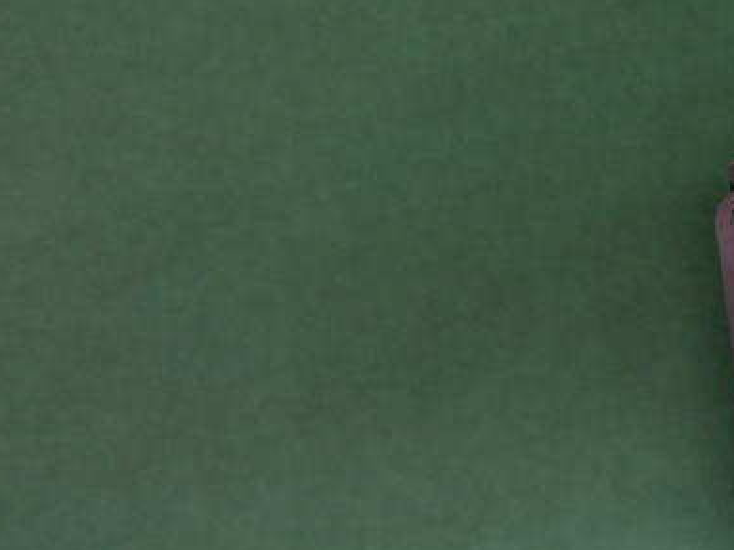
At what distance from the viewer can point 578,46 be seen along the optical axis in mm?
257

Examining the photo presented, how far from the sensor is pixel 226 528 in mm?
239

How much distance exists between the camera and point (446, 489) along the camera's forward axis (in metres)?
0.233

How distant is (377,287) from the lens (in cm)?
24.8

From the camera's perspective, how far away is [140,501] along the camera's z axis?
0.798ft
